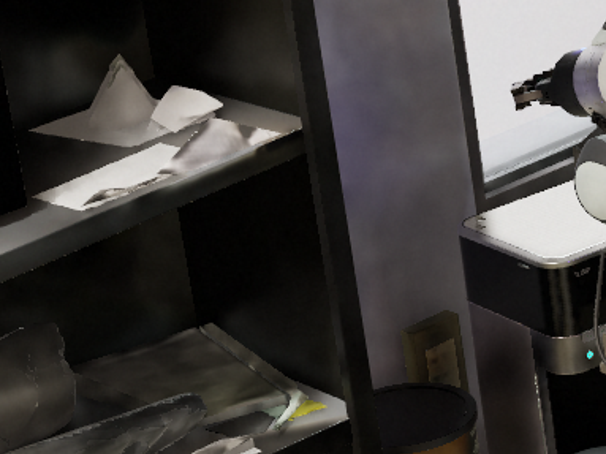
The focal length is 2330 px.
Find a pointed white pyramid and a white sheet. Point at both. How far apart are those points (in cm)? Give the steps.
Pointed white pyramid: at (124, 114), depth ≈ 239.9 cm
White sheet: at (71, 193), depth ≈ 222.9 cm
Gap in the image plane ≈ 7.4 cm
Depth gap = 239.9 - 222.9 = 17.0 cm
Total distance = √(gap in the image plane² + depth gap²) = √(7.4² + 17.0²) = 18.5 cm
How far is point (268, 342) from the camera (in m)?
2.514
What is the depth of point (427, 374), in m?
2.816
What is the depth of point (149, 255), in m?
2.577
